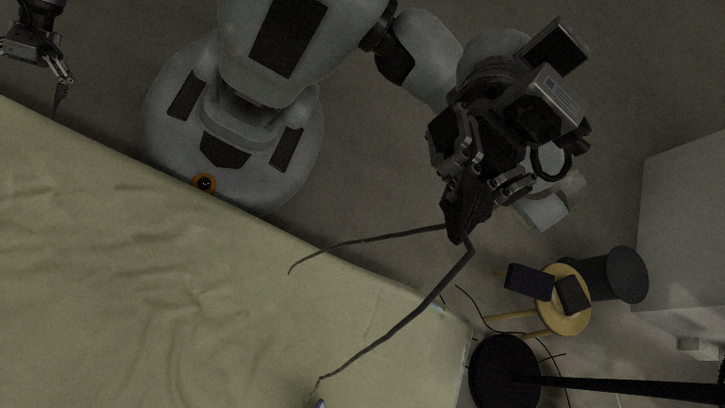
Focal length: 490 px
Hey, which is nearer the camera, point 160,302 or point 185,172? point 160,302
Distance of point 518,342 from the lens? 2.05 meters
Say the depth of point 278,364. 1.19 meters
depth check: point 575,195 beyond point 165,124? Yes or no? no
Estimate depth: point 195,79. 1.51 meters
